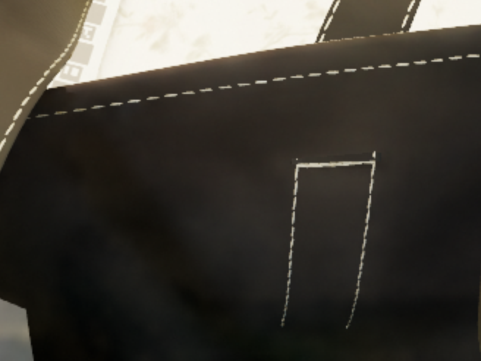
Prompt: Along the gripper frame's vertical axis, how far is the spot at pixel x=389, y=327 from where the gripper points?
Response: Down: 4.3 inches.

Prompt: distance from camera to the spot at pixel x=387, y=178?
Response: 9.9 inches.

Prompt: What's the distance to the spot at pixel x=389, y=327 from the camera position?
Response: 12.7 inches.

Prompt: Left/right offset of the spot at pixel x=387, y=178 with respect to the end effector?
Response: Right: 1.8 inches.

Prompt: Horizontally speaking, is the spot at pixel x=389, y=327 right of the tool tip?
Response: Yep.

